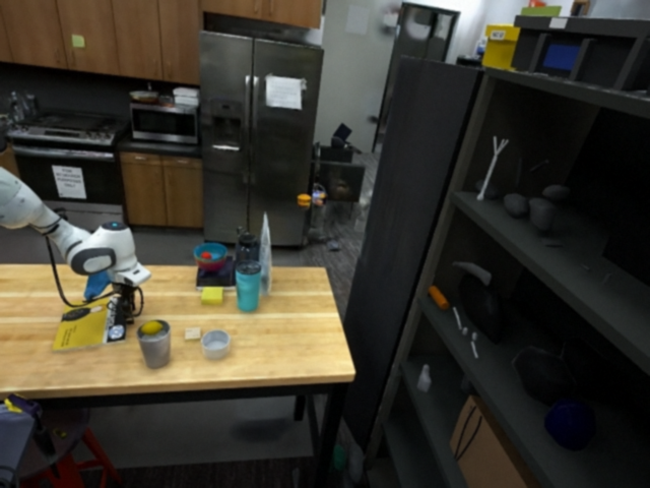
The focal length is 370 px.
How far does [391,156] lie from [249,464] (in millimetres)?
1651

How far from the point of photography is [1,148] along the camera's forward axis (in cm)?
49.5

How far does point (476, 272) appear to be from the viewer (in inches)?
46.77

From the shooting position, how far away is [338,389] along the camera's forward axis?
1.227 m

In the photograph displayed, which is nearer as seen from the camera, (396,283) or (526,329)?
(526,329)

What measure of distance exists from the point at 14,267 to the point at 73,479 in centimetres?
78.9

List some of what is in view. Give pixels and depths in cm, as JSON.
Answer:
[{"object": "black box", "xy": [214, 277], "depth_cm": 142.4}, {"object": "tall gray cup", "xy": [153, 360], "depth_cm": 107.3}, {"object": "teal tumbler", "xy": [247, 296], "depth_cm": 131.7}, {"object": "silvery white bag", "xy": [265, 266], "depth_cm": 137.9}, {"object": "low light gray container", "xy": [212, 345], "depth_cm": 119.9}, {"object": "dark water bottle", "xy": [246, 250], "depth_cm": 138.9}]

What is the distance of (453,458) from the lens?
1221 mm

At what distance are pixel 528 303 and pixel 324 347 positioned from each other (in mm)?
812

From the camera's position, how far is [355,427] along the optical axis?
1.992m

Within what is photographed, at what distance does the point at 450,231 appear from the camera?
1329 mm

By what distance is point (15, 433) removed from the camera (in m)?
0.865

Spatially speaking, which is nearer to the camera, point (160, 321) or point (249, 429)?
point (160, 321)

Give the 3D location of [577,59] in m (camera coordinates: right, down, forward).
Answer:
(0.538, -0.393, 0.796)

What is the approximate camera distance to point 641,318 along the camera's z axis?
693 millimetres

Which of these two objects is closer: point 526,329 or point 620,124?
point 620,124

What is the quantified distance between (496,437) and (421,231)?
2.234ft

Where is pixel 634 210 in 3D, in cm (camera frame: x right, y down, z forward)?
(70.5, -7.5, 85.1)
